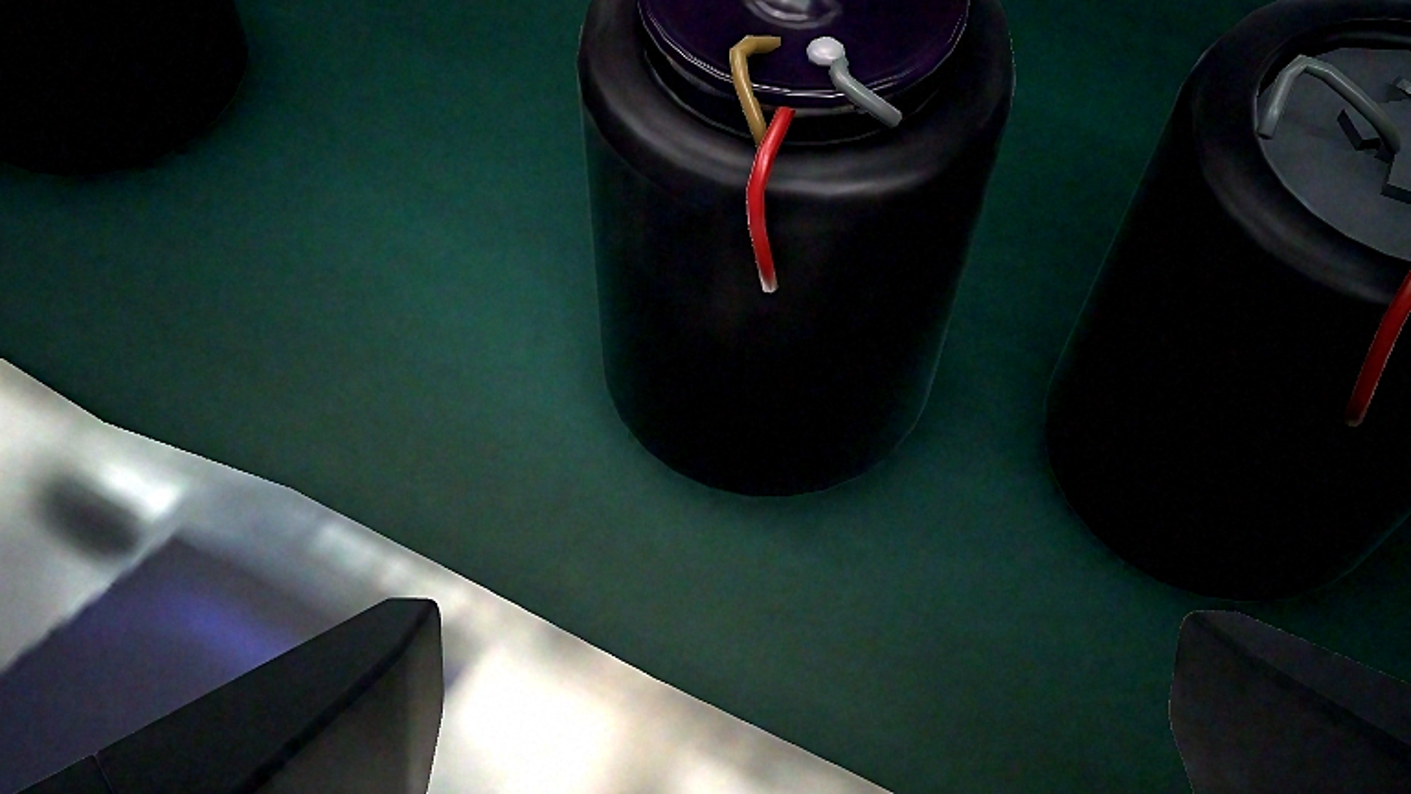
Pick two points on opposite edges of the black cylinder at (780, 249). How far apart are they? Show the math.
Real size ~ 5.9 cm
Edge pixels: (591, 249), (971, 249)
Apparent size = 971 - 591 = 380 px
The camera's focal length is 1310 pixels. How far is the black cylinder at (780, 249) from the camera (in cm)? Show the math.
Depth = focal length * real size / apparent size = 1310 * 5.9 / 380 = 20.3 cm
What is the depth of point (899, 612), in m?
0.228
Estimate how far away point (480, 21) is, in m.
0.306
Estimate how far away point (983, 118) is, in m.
0.176
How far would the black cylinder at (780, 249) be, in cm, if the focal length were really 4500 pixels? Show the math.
Depth = focal length * real size / apparent size = 4500 * 5.9 / 380 = 69.9 cm
